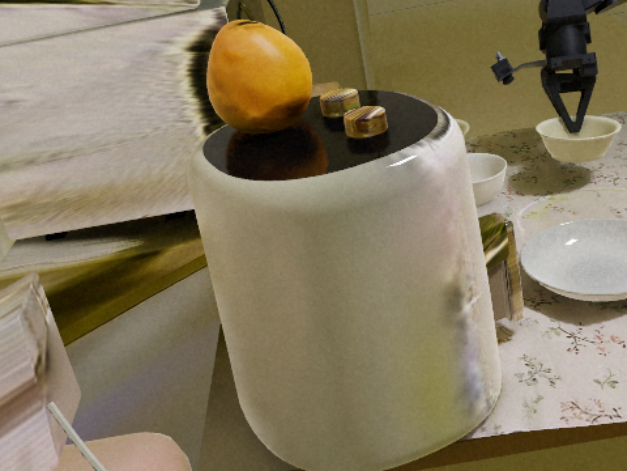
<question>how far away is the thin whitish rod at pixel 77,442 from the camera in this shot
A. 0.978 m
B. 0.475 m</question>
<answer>B</answer>
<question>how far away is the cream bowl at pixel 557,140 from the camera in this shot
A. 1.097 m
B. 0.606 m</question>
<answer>A</answer>
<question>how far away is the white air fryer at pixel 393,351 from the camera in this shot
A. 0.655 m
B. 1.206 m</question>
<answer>A</answer>
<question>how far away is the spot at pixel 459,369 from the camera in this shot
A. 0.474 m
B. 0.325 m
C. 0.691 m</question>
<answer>C</answer>
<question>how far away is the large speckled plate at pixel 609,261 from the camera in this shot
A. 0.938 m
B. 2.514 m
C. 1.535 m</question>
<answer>A</answer>
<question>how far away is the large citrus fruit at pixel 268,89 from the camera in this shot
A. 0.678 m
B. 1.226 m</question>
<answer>A</answer>
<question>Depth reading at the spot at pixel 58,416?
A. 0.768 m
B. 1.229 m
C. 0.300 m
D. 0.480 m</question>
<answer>D</answer>
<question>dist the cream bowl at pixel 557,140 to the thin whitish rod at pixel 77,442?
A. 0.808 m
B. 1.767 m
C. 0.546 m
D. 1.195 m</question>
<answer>A</answer>
